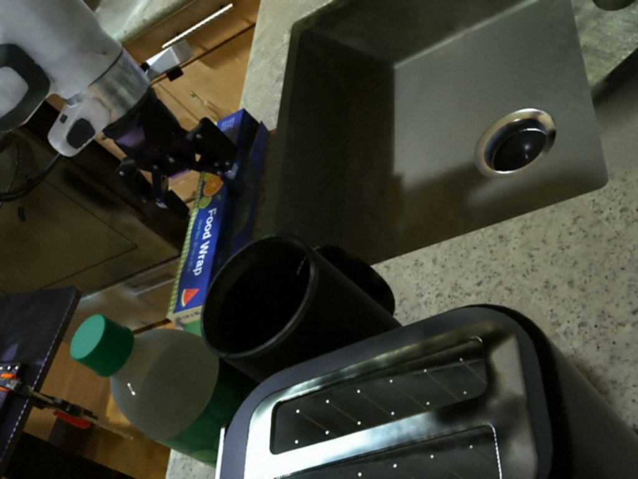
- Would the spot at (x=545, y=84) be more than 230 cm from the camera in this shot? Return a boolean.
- false
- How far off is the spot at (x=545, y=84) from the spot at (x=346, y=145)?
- about 32.3 cm
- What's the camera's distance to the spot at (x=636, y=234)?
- about 60.1 cm
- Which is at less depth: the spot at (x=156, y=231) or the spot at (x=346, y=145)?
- the spot at (x=346, y=145)
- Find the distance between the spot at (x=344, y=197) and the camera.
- about 110.2 cm
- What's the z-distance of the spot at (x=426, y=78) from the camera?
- about 114.0 cm
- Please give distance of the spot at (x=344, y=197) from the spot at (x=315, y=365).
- about 65.4 cm
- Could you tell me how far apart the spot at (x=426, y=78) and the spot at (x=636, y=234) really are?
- about 59.8 cm
